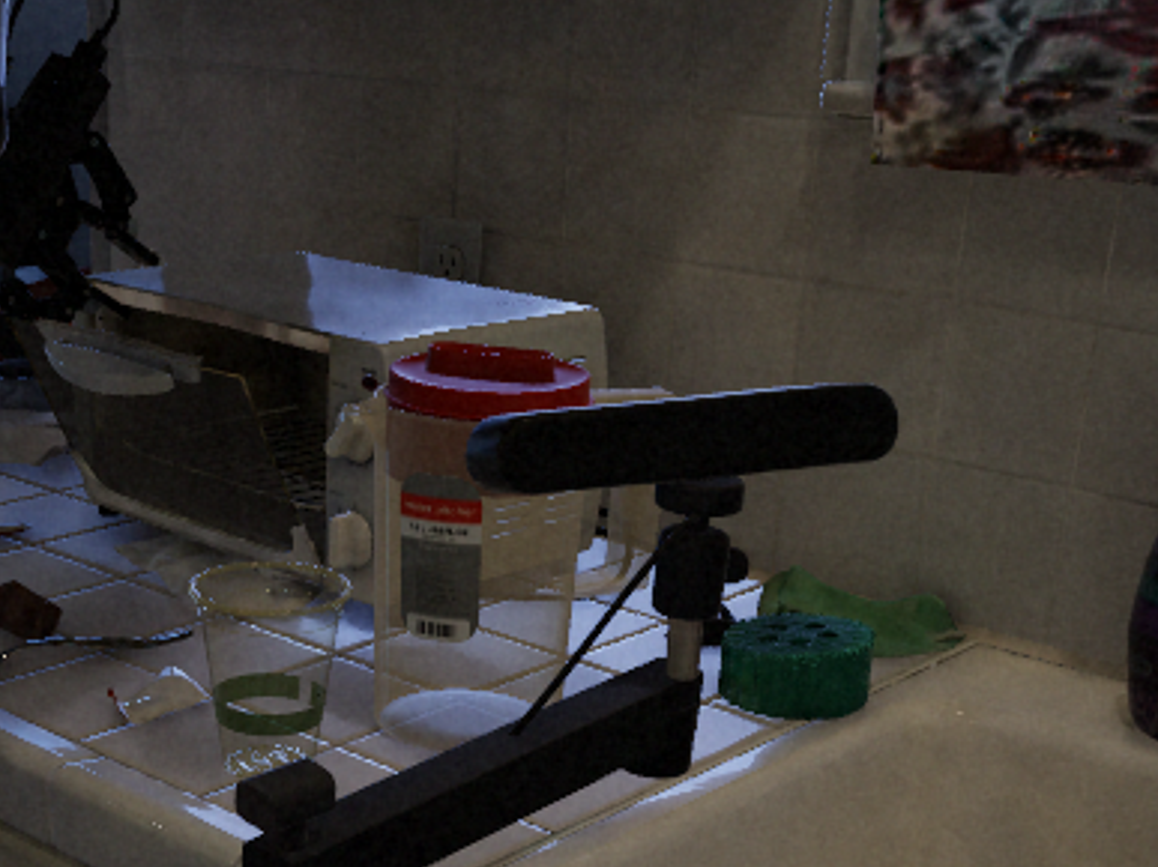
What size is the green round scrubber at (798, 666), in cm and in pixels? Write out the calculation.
Real span ≈ 9.2 cm
Edge pixels: (721, 666), (869, 666)
Span in the image = 869 - 721 = 148 px
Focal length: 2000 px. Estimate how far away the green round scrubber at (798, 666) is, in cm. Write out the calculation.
Depth = focal length · real span / span in the image = 2000 · 9.2 / 148 = 124.3 cm
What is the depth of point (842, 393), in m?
0.765
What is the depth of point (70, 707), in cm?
125.2
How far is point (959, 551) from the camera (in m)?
1.403
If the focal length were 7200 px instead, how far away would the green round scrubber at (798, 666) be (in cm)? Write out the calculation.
Depth = focal length · real span / span in the image = 7200 · 9.2 / 148 = 447.6 cm
